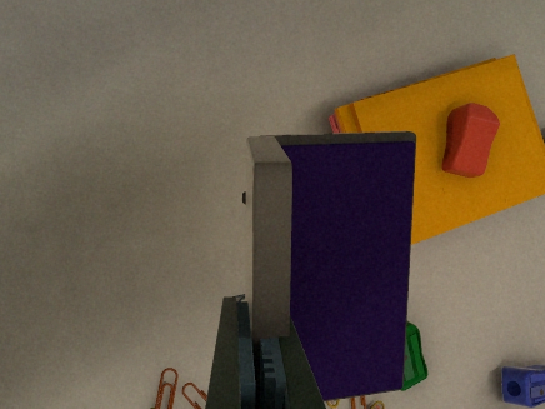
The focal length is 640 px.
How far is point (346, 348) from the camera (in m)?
0.220
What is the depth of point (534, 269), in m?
0.375
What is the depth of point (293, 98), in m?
0.344
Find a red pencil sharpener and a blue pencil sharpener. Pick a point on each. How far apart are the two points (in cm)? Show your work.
Red pencil sharpener: pixel (480, 129), depth ~ 31.7 cm
Blue pencil sharpener: pixel (531, 379), depth ~ 34.5 cm
Offset in the image plane ~ 13.7 cm
Depth offset = 34.5 - 31.7 = 2.8 cm
Total distance = sqrt(offset in the image plane**2 + depth offset**2) = sqrt(13.7**2 + 2.8**2) = 14.0 cm
